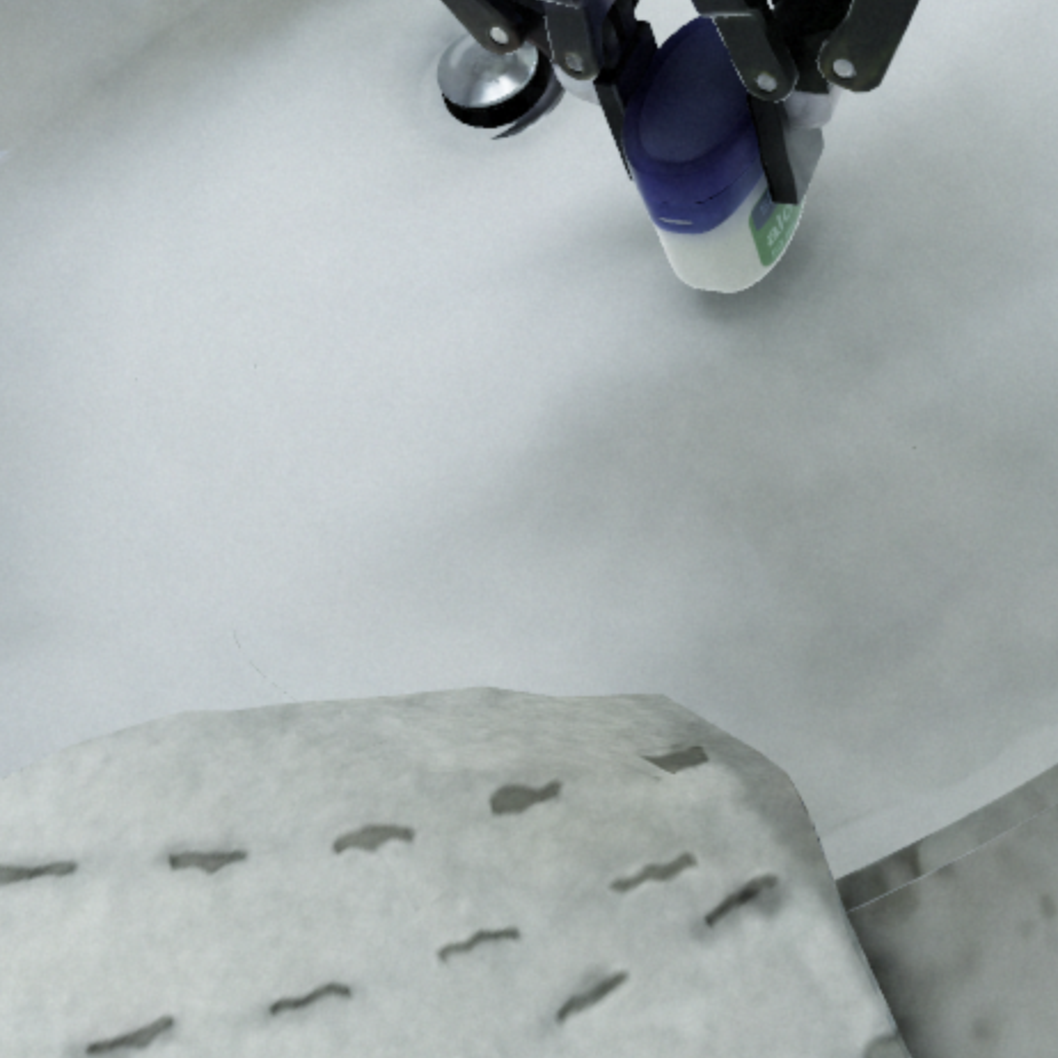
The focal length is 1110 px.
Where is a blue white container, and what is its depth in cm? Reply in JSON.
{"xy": [695, 161], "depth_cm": 25.1}
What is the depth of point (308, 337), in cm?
33.1
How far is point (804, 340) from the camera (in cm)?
29.6
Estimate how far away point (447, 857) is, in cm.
12.8
